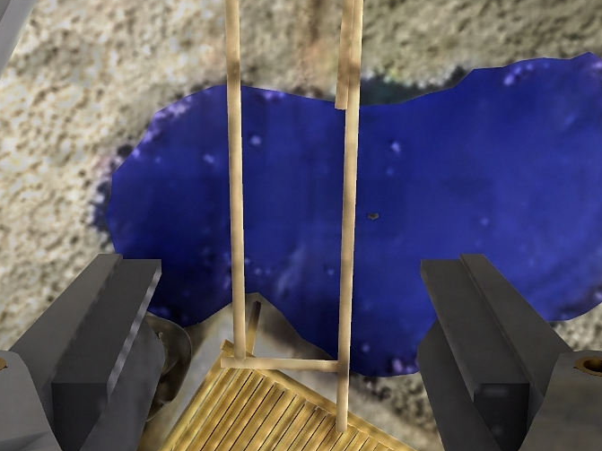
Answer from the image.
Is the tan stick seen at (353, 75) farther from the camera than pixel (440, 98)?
No
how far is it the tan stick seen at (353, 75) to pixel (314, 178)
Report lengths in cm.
7.5
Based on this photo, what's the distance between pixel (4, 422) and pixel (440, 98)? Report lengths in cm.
19.5
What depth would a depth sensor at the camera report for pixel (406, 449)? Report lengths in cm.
25.9
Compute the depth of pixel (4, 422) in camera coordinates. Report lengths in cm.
10.4
